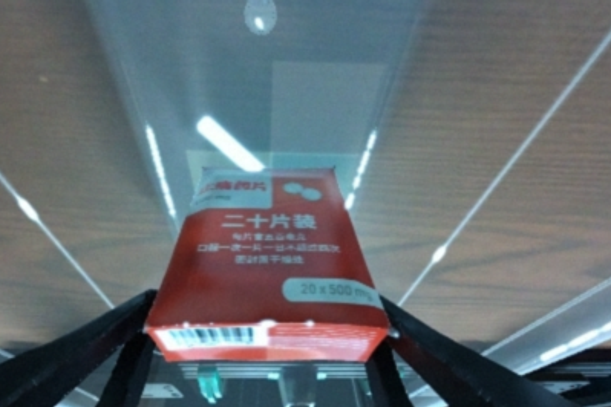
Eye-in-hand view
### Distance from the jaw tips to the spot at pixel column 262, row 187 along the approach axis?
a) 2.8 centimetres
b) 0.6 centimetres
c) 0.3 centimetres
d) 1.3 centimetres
a) 2.8 centimetres

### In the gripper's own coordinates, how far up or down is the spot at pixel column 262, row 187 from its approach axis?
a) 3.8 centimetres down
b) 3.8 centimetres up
b) 3.8 centimetres up

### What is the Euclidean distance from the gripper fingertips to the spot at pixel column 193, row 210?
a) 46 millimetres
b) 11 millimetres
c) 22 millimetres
a) 46 millimetres

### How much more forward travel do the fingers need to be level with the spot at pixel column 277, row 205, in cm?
1.5 centimetres

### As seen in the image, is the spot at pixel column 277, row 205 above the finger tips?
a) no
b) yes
b) yes

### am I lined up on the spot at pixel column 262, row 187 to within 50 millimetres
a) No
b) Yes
b) Yes

